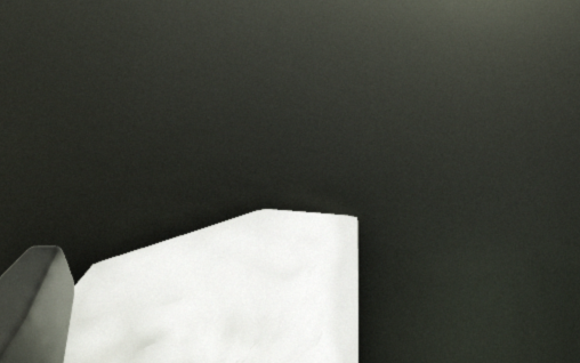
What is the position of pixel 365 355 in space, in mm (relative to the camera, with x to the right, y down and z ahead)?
(15, 34, 157)

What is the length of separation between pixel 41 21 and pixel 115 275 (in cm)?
4.9

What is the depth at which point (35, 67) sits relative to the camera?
0.496 ft

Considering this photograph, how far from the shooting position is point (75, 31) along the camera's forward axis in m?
0.149

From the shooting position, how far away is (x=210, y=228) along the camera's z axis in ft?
0.473

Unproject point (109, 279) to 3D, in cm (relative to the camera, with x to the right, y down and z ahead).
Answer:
(-3.1, 1.7, 14.2)

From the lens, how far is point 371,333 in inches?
6.14

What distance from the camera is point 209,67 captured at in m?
0.149

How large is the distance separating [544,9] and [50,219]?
0.101m

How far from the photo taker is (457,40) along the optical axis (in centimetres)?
14.5

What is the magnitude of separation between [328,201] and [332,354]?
2.9 centimetres

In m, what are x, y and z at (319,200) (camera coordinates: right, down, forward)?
(0.006, 0.004, 0.152)

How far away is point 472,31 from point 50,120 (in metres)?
0.080

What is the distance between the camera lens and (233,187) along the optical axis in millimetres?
153

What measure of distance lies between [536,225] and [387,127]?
3.4 centimetres

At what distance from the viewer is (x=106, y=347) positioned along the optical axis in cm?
14.1

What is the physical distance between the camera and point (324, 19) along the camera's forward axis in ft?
0.479
